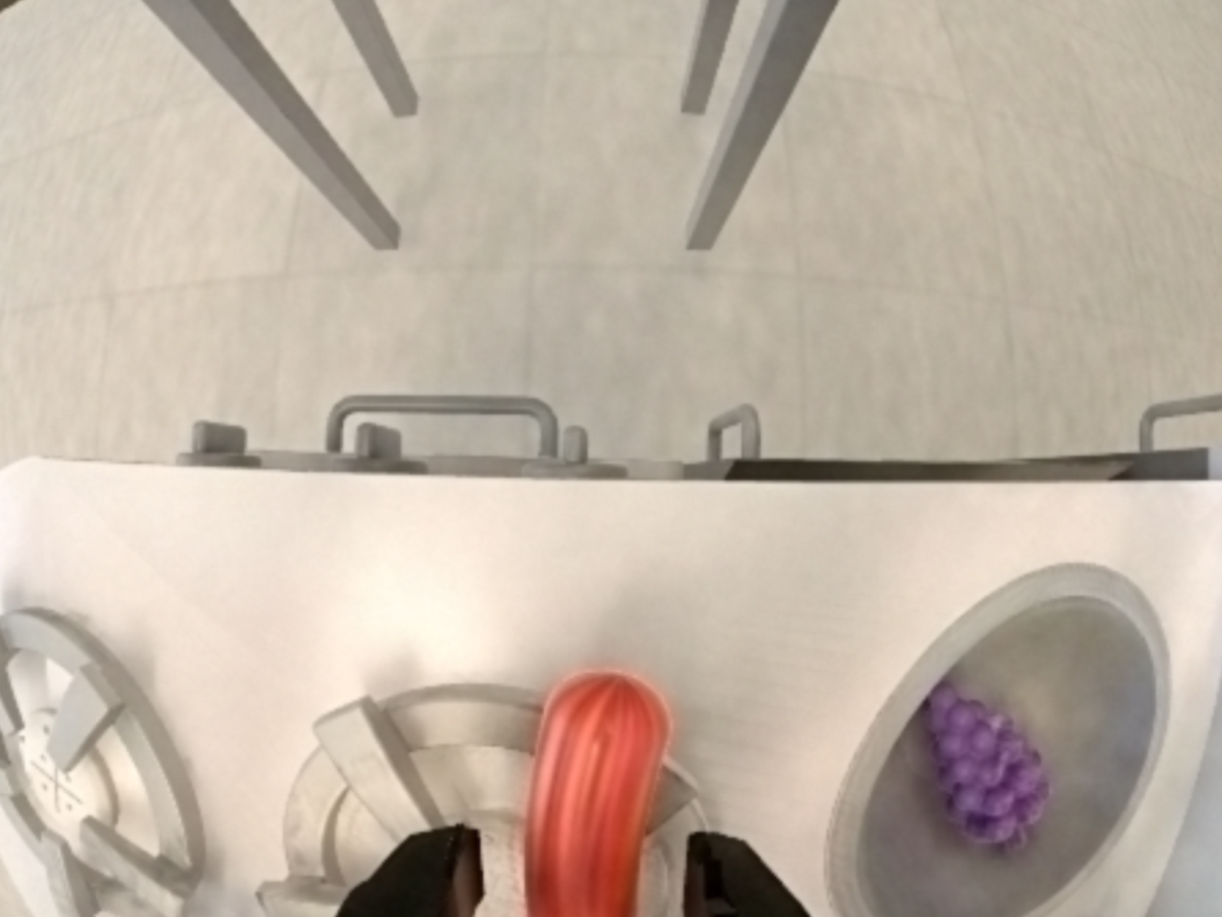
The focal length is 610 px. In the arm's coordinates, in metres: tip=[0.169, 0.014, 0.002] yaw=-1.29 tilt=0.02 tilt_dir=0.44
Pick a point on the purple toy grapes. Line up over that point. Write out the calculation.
Purple toy grapes: at (998, 805)
Where the gripper would land: (582, 834)
Gap right in the picture ≈ 0.154 m
Gap up in the picture ≈ -0.039 m (measured in the arm's xy plane; from this camera angle, the point appears above the landing spot)
Picture right, in the arm's axes = (cos(yaw), sin(yaw)) = (cos(-1.29), sin(-1.29)) = (0.277, -0.961)
Picture up, in the arm's axes = (-sin(yaw), cos(yaw)) = (0.961, 0.277)
Move = gap right × picture right + gap up × picture up = 0.154 × (0.277, -0.961) + (-0.039) × (0.961, 0.277) = (0.005, -0.159) m
New position = tip + move = (0.169, 0.014) + (0.005, -0.159) = (0.174, -0.145) m
Distance to move = √(0.005² + (-0.159)²) = 0.159 m
Lined up to begin with (within 0.02 m)? 0.159 ≥ 0.02, so no
